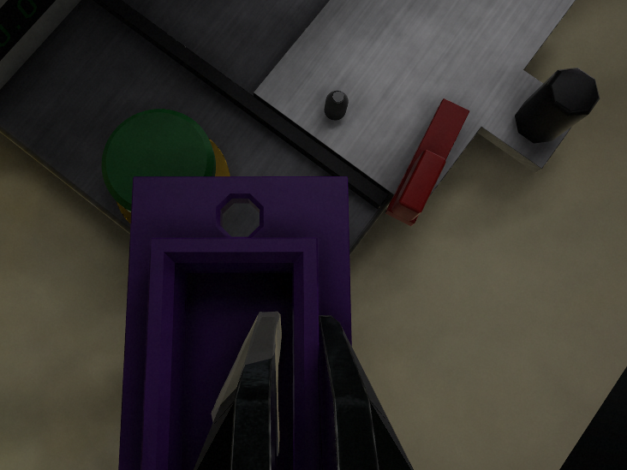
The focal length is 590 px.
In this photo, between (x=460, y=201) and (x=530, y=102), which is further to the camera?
(x=460, y=201)

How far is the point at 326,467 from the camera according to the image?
0.367ft

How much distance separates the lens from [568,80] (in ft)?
0.627

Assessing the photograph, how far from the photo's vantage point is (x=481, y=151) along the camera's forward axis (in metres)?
0.248

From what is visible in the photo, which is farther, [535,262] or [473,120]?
[535,262]

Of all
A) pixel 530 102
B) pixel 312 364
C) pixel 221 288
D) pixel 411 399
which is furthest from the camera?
pixel 411 399

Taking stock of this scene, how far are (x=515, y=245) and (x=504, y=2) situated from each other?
0.094 m

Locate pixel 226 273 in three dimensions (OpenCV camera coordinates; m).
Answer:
(-0.021, 0.009, 0.140)

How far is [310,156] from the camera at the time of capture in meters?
0.214

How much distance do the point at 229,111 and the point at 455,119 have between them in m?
0.082

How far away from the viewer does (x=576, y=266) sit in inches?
9.50

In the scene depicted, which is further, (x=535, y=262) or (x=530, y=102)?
(x=535, y=262)

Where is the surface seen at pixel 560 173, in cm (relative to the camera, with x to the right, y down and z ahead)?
(10.1, -2.5, 24.8)

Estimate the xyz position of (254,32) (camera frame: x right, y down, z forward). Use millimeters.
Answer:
(-23, -78, 225)

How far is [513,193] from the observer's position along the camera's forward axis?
0.804 feet

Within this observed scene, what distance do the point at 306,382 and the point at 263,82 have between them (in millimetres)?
131

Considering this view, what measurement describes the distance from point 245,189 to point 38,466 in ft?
0.499

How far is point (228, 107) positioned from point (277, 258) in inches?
4.44

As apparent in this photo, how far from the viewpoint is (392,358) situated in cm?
23.1

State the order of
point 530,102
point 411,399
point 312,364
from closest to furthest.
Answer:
point 312,364
point 530,102
point 411,399

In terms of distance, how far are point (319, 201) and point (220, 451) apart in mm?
65

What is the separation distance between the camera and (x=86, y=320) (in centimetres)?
22.7

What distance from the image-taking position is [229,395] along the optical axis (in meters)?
0.108
